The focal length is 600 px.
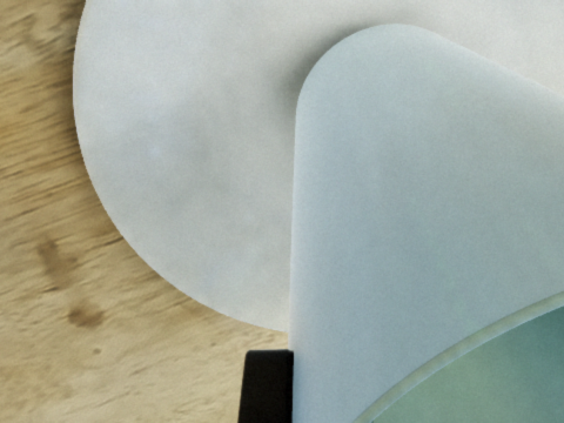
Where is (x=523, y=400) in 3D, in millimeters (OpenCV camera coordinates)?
(55, 43, 134)

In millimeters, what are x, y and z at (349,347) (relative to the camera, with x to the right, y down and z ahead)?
(8, 16, 70)

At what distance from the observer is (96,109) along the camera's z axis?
0.560ft

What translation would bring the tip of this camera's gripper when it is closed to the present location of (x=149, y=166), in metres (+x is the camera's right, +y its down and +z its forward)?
(-0.043, -0.043, 0.091)

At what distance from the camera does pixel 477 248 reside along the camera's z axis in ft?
0.213

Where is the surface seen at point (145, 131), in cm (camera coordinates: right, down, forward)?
(-4.1, -2.4, 18.2)

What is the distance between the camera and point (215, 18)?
172 millimetres

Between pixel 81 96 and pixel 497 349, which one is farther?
pixel 81 96

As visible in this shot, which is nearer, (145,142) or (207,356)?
(145,142)

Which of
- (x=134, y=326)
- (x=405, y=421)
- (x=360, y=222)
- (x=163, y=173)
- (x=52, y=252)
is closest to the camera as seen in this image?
(x=360, y=222)

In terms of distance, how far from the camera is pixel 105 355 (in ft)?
0.802

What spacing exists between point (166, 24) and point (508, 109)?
0.106 m

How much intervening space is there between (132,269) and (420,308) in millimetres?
174

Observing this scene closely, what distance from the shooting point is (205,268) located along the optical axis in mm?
208

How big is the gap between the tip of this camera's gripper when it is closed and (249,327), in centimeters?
15.0

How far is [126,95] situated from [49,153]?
3.9 cm

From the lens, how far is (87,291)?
22.6 centimetres

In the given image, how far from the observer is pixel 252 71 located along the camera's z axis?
18.3 centimetres

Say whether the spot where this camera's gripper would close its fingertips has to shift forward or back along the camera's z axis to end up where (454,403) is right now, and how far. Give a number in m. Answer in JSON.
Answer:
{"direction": "forward", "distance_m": 0.041}

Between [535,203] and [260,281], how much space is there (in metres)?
0.156

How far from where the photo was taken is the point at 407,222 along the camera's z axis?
3.04 inches

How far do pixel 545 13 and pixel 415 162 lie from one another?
0.119 meters

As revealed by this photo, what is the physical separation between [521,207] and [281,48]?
12.6 centimetres

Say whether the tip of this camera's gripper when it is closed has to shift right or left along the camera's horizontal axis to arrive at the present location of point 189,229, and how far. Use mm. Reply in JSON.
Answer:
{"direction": "left", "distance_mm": 33}

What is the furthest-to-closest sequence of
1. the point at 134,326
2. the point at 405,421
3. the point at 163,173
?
1. the point at 134,326
2. the point at 163,173
3. the point at 405,421

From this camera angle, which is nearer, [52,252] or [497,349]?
[497,349]

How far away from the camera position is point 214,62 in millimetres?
180
